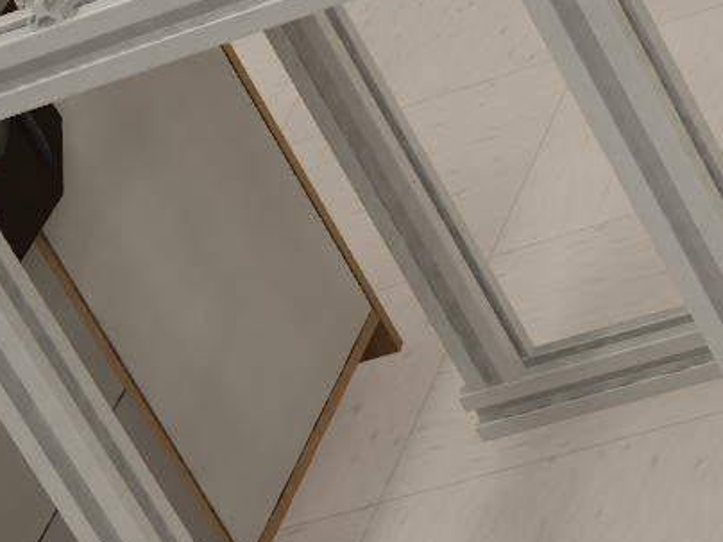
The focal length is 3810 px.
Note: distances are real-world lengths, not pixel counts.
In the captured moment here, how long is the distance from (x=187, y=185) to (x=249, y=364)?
0.421ft

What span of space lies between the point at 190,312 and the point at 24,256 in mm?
208

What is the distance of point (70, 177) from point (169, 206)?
0.371ft

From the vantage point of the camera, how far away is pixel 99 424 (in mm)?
2096

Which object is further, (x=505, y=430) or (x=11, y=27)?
(x=505, y=430)

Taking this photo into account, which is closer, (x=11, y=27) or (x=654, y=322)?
(x=11, y=27)

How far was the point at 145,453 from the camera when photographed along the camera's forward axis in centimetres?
243.7

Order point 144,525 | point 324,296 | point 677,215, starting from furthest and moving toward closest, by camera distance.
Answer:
point 324,296 → point 144,525 → point 677,215

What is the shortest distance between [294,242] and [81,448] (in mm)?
619

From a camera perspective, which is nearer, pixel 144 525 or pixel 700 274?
pixel 700 274

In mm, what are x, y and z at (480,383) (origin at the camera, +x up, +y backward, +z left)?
(-76, -2556, -80)

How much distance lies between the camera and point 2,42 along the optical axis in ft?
6.362

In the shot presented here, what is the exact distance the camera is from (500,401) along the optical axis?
2560mm

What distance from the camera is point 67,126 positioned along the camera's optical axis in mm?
2457

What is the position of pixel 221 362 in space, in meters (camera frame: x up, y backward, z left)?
(-0.061, -2.546, 0.094)

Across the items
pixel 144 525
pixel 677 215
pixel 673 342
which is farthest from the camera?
pixel 673 342

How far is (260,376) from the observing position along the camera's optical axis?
258.5cm

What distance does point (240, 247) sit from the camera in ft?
8.554

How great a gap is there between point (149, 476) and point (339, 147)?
1.385 ft

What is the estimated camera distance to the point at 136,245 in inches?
98.14

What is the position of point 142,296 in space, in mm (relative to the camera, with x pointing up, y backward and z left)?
(-16, -2482, 143)

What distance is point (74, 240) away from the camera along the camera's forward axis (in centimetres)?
243.0

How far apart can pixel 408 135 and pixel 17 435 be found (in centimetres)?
50.2
